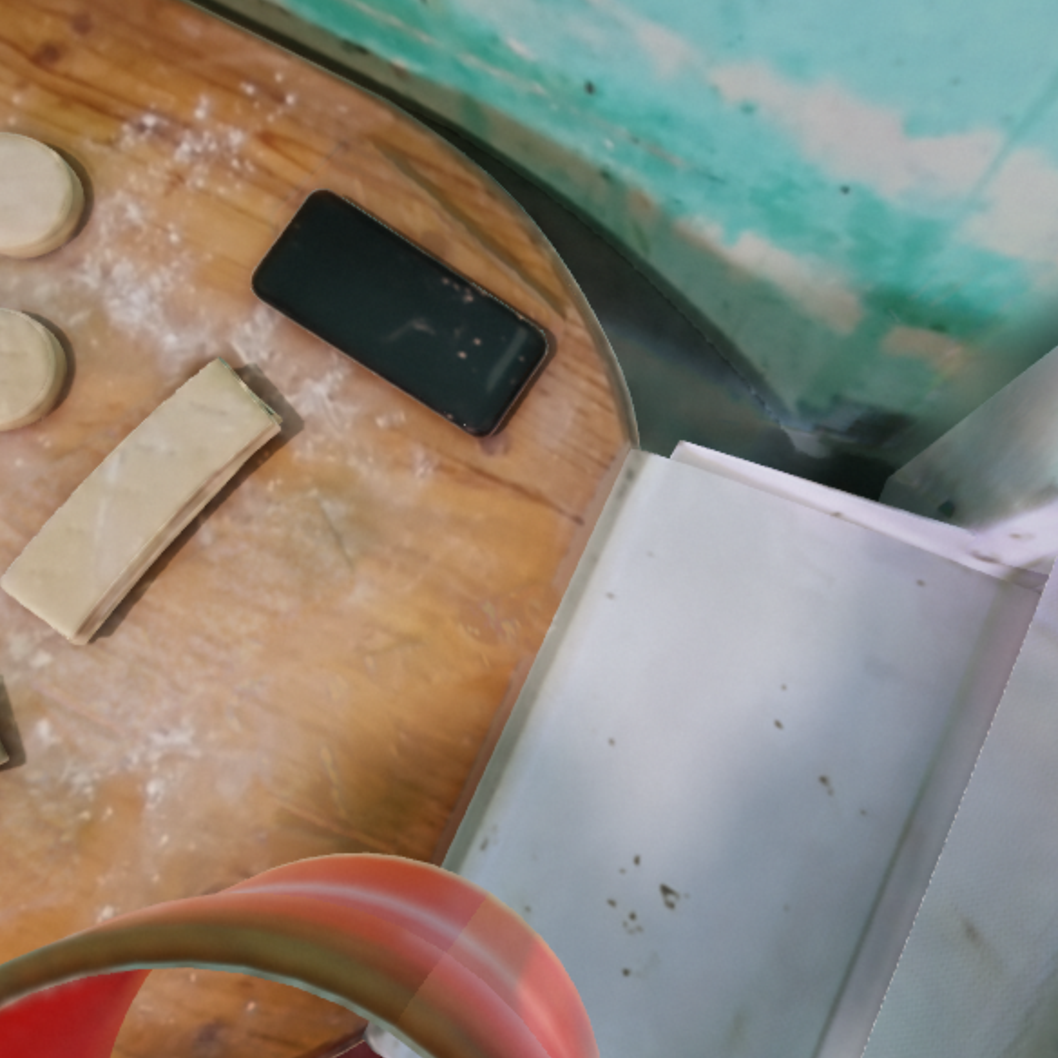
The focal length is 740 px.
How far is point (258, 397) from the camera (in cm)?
41.4
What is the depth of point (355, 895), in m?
0.079
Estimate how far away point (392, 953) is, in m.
0.063
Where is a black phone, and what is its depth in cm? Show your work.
Pixel: (412, 334)
Opposite edges: (279, 234), (519, 394)
Size in the image = √((519 - 279)² + (394 - 234)²) = 288 px
Real size ≈ 16.5 cm
Distance = focal length · real size / size in the image = 740 · 16.5 / 288 = 42.4 cm
